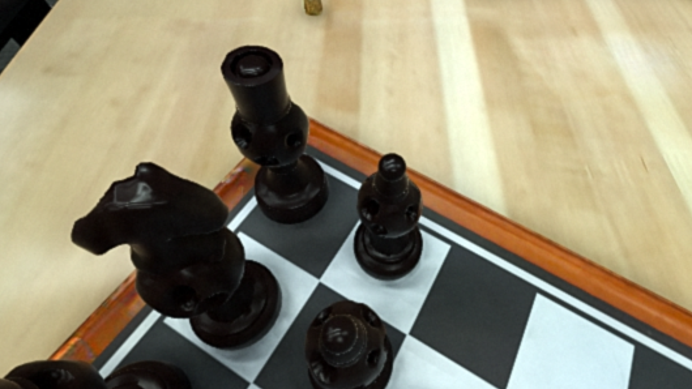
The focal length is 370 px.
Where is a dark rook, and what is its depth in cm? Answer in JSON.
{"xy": [298, 180], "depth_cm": 14.8}
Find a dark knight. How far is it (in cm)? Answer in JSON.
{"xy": [182, 221], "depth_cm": 7.2}
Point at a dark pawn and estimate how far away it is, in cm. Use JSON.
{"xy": [351, 368], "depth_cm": 8.4}
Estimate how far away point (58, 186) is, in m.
0.177
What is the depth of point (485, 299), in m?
0.147
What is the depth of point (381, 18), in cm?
27.0
